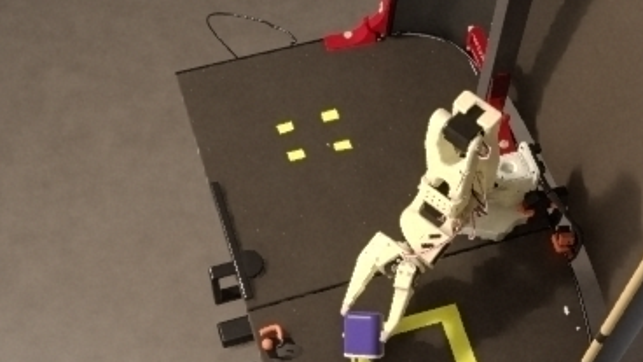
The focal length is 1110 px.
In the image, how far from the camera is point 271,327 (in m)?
1.293

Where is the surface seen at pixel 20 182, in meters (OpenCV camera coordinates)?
(-0.605, 0.004, 2.262)

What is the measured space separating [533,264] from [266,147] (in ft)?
1.222

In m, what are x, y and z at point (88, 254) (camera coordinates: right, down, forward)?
(-0.453, 0.143, 2.177)

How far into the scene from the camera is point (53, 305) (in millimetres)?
2120

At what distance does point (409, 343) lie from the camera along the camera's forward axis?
1295 mm

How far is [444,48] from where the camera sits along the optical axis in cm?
152.6

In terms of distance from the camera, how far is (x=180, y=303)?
212.3 cm

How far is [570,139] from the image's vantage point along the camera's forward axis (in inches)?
54.51

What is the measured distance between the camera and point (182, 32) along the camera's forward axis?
8.097 ft

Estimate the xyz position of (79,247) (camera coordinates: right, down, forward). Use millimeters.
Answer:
(-471, 130, 2185)

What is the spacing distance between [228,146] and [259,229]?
131mm

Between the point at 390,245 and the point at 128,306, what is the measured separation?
0.990 meters

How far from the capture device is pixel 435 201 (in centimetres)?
124.7

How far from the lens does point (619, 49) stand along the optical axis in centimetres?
124.0
